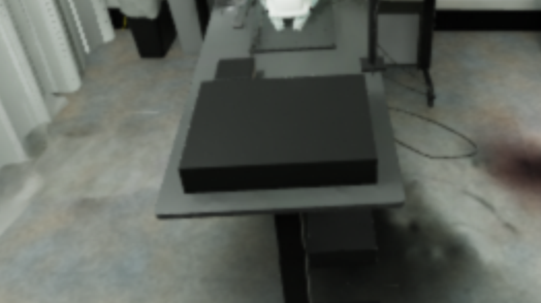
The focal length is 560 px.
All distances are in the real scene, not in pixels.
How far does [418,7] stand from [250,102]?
1.571 m

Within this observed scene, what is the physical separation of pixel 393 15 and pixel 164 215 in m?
1.862

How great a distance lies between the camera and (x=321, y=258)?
212.5 cm

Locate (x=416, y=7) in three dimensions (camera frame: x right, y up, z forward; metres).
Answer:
(0.750, 0.739, 2.756)

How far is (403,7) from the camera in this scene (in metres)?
2.768

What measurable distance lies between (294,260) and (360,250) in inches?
17.86

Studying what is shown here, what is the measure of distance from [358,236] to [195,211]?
901mm

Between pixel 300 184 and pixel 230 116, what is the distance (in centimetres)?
27.3

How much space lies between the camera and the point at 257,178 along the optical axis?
4.589 feet

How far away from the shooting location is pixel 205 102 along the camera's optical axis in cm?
157.2

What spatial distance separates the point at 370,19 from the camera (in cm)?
164.7

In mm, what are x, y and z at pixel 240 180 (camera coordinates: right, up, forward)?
(-70, -67, 1406)

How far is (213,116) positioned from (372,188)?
46.2 cm

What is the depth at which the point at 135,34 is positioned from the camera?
3.256 meters

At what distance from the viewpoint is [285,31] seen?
6.448ft

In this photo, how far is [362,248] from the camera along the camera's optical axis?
6.846 feet

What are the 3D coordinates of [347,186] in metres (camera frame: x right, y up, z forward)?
(0.194, -0.085, 1.406)

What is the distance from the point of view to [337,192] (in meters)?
1.395
